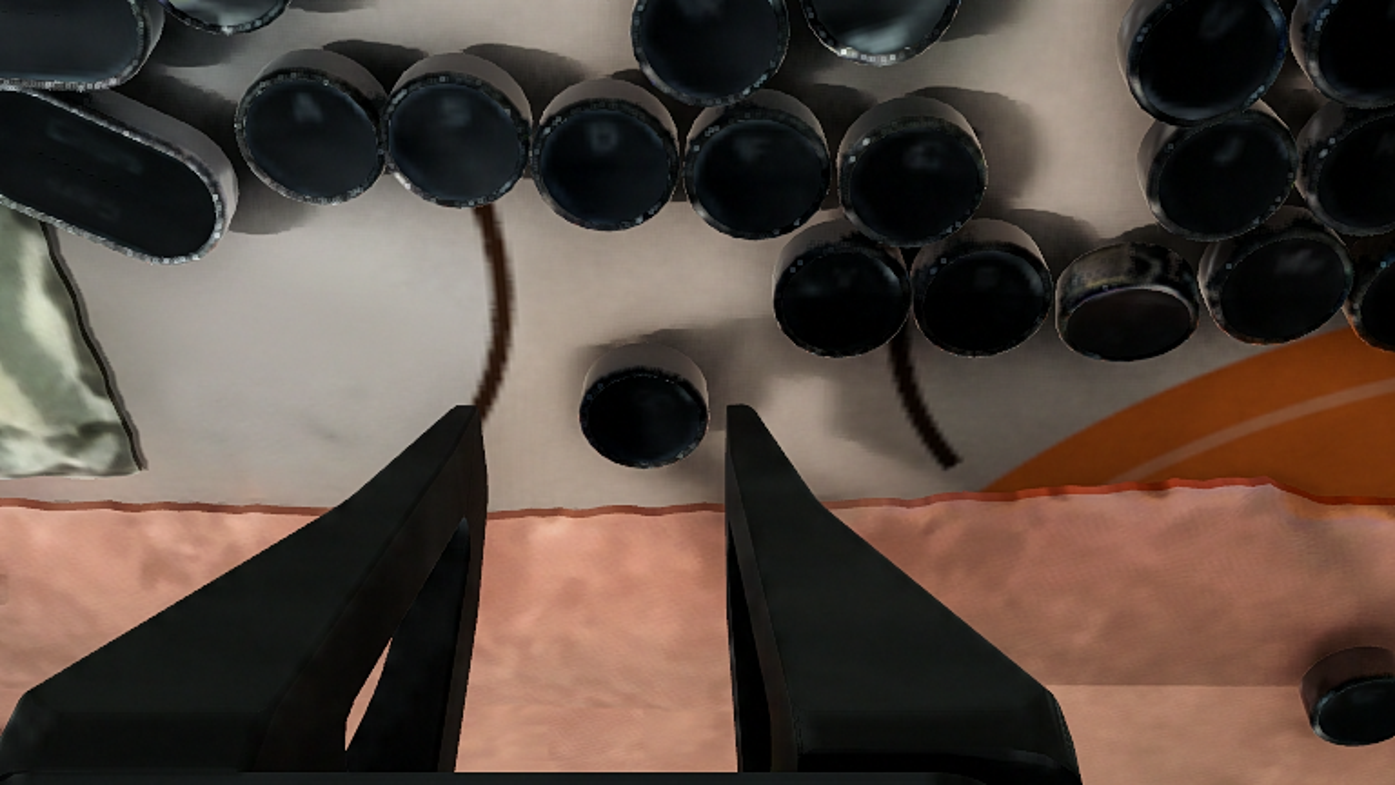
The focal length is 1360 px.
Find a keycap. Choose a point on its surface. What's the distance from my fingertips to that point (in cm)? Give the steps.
Where the fingertips would meet: pixel (605, 444), depth ≈ 17.1 cm
Keycap: pixel (329, 95), depth ≈ 14.7 cm
Ahead = object depth - fingertip depth = 14.7 - 17.1 = -2.4 cm
Right of the fingertips ≈ -2.8 cm
Down from the fingertips ≈ -3.9 cm
Straight-line distance = sqrt(ahead^2 + right^2 + down^2) = sqrt((-2.4)^2 + (-2.8)^2 + (-3.9)^2) = 5.4 cm
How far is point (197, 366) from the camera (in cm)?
18.2
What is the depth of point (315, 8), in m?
0.152
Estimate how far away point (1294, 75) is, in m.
0.157
